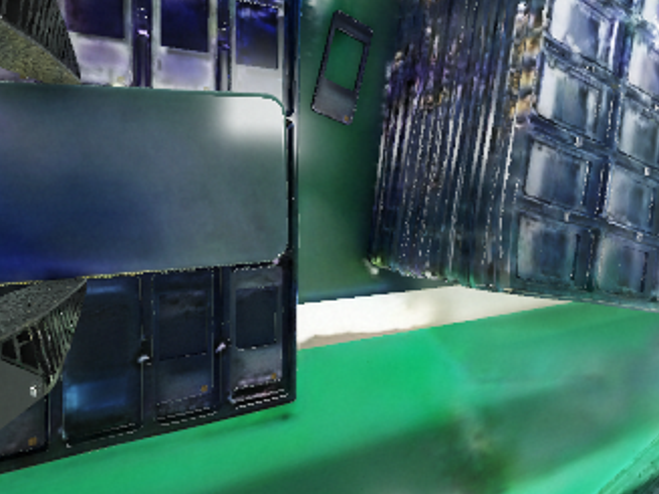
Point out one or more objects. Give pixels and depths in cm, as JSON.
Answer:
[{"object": "black tray grid", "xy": [119, 351], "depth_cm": 33.6}]

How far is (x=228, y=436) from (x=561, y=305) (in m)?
0.542

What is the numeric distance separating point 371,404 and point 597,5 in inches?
17.92

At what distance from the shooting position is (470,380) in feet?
2.104

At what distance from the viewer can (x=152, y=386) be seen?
0.348m

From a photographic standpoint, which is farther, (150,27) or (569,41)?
(569,41)

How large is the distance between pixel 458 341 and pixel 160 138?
0.525 meters

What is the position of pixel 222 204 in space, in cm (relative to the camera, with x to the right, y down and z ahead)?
(-4.9, -1.9, 19.2)

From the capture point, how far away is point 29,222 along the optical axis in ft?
0.511

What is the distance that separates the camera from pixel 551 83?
15.85 inches

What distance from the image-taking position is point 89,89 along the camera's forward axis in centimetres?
16.0

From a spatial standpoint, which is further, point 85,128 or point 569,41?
point 569,41

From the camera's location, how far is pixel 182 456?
16.27 inches

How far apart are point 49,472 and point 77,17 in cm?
35.9

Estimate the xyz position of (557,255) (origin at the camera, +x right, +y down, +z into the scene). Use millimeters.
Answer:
(198, 4, 443)

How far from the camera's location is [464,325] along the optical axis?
0.622 metres

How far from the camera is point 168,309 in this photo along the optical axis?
1.163 feet

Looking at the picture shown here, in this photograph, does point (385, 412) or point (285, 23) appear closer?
point (285, 23)
